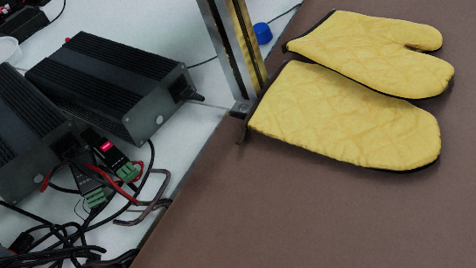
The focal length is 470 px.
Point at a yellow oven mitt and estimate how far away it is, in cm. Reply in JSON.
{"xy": [353, 38], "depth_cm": 65.0}
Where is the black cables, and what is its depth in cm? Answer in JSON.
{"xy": [41, 259], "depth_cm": 50.2}
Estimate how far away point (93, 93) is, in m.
0.645
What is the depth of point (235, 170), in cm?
55.4
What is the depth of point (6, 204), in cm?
60.2
